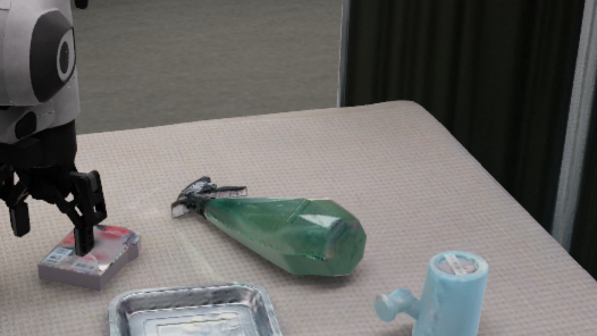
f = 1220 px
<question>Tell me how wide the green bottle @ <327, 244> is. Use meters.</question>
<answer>Roughly 0.09 m</answer>
